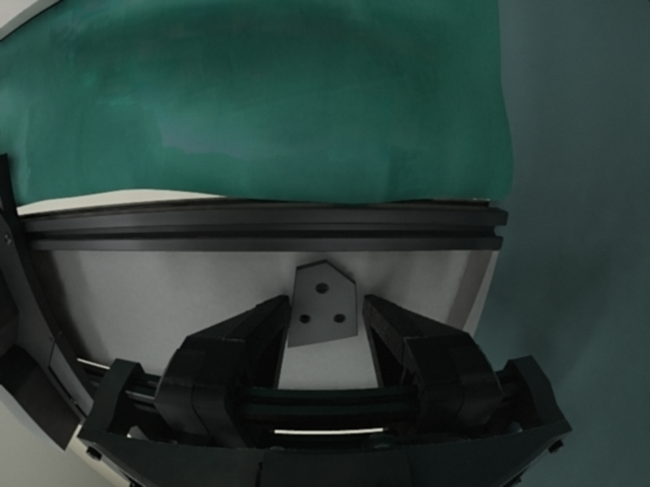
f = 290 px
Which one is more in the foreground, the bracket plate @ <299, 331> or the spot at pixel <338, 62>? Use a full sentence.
Between the bracket plate @ <299, 331> and the spot at pixel <338, 62>, the lens is nearest to the spot at pixel <338, 62>.
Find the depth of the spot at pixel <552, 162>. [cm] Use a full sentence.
The z-distance from the camera to the spot at pixel <552, 162> is 8.7 centimetres.
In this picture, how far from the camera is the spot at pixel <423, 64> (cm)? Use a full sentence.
The range from the camera to the spot at pixel <423, 64> is 9.8 centimetres.
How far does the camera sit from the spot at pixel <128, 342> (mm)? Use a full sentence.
Seen from the camera, the spot at pixel <128, 342> lies at a depth of 173 millimetres.
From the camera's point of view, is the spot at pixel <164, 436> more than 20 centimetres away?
no
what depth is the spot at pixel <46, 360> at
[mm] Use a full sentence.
The spot at pixel <46, 360> is at a depth of 144 millimetres.
